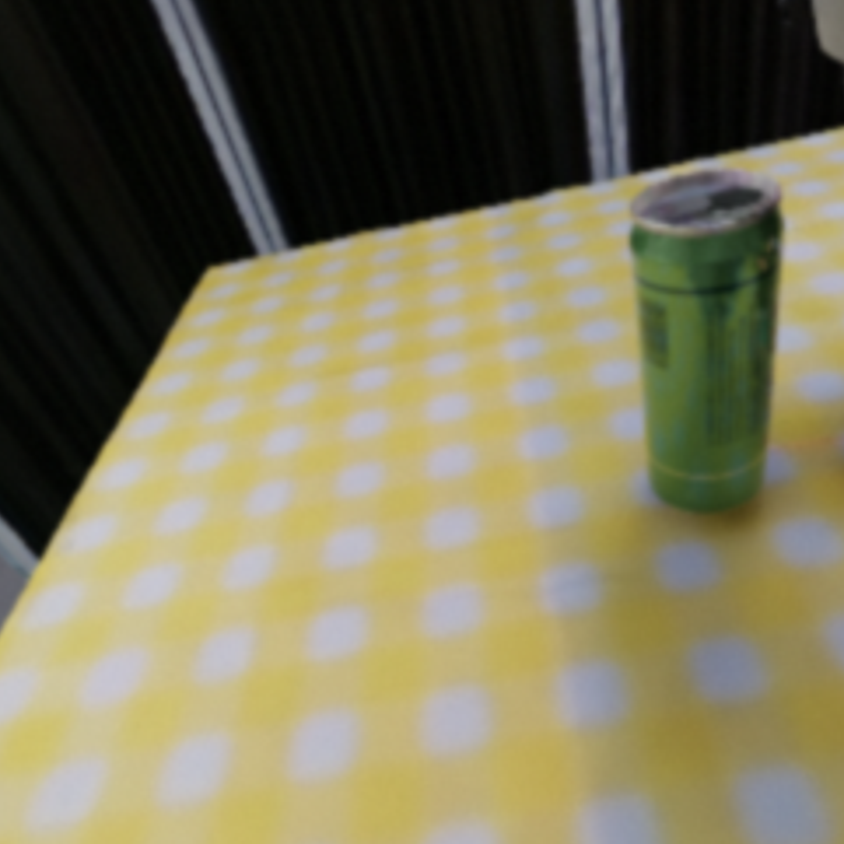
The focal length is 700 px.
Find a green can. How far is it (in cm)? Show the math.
Position in the image: (709, 457)
Edges: (707, 172), (707, 514)
Size in the image = 514 - 172 = 342 px
Real size ~ 14.9 cm
Depth = focal length * real size / size in the image = 700 * 14.9 / 342 = 30.5 cm
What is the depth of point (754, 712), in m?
0.259
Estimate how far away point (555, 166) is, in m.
1.004
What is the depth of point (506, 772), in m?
0.259
